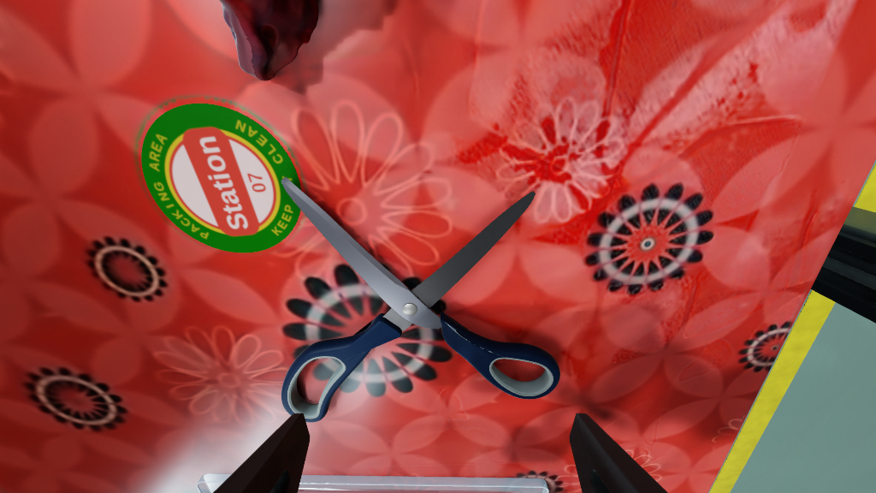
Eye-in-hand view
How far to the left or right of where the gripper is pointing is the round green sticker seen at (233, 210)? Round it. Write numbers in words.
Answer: Ten centimetres left.
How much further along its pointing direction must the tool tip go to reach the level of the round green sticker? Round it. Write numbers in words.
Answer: Eight centimetres.
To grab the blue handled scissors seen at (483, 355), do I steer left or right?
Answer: Right.
